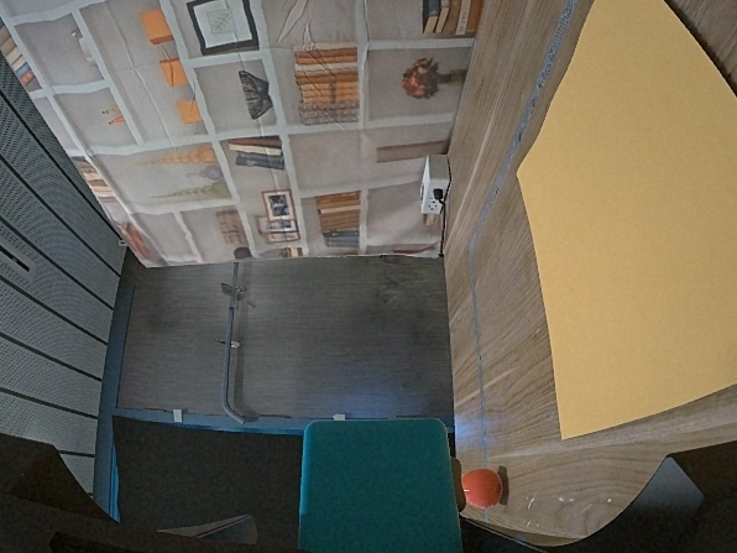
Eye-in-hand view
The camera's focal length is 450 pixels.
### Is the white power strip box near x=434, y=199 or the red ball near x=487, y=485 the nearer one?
The red ball is closest.

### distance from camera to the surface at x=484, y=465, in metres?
Close to 0.635 metres.

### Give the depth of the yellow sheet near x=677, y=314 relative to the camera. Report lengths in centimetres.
It's 22.5 centimetres away.

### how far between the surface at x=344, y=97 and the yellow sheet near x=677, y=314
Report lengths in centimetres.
About 68.2 centimetres, straight-line.

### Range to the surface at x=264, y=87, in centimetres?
73.2 centimetres, roughly.

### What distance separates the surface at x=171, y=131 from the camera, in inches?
31.7 inches.

